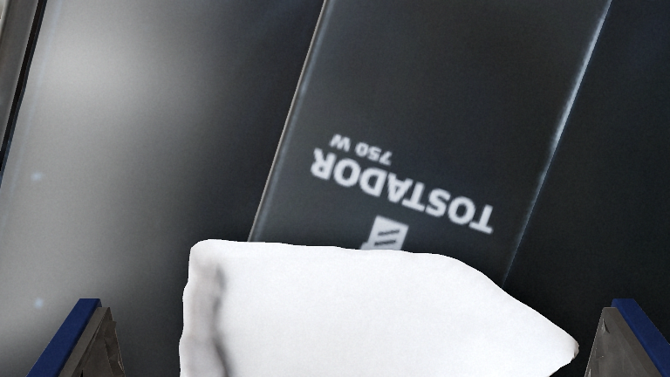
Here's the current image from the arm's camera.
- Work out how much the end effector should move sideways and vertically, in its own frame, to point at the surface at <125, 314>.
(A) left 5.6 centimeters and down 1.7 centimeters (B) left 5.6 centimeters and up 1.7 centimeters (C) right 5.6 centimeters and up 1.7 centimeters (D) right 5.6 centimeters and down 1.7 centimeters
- A
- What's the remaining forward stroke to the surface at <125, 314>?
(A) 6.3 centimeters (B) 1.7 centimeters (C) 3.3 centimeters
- C
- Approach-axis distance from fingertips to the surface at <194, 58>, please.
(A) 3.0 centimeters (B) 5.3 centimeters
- B
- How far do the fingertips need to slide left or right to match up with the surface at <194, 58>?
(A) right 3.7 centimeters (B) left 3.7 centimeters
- B
